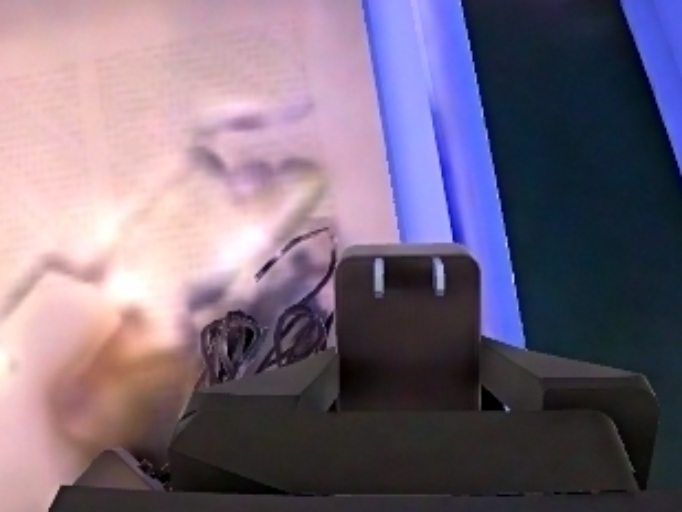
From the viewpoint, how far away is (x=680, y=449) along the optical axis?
1.238 ft

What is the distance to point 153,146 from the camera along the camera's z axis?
38.8 cm

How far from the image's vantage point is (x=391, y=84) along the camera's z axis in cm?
38.3

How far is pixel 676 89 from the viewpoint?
1.293 feet

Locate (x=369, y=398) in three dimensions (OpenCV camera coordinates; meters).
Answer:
(0.007, 0.033, 0.193)

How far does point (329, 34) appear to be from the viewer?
1.323 ft

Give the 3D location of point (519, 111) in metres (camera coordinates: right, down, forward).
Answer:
(0.087, -0.071, 0.406)

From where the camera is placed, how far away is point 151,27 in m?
0.400

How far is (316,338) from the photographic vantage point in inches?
14.75

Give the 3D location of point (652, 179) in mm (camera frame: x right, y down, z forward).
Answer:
(155, -38, 403)

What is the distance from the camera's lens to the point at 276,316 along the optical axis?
37.6 centimetres

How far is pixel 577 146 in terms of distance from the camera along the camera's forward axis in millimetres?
404
